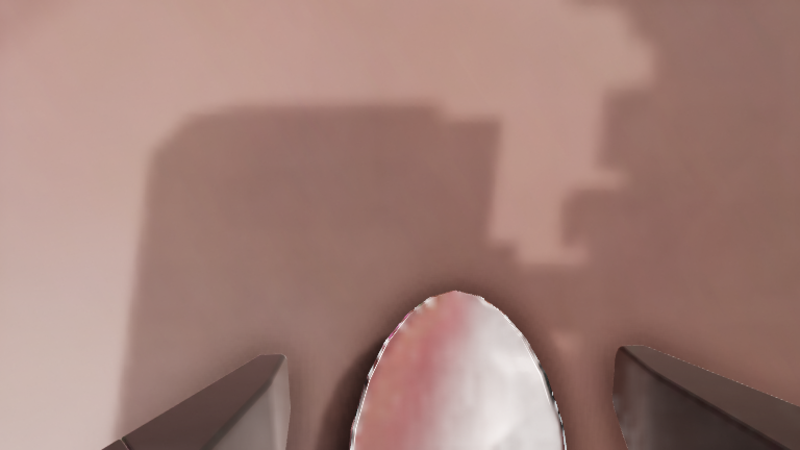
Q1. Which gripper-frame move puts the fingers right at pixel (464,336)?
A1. Right 0.003m; up 0.005m; forward 0.007m.

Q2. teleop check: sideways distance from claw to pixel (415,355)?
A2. Left 0.006m.

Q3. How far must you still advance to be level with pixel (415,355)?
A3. Around 0.006m.

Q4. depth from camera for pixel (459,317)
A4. Around 0.115m.

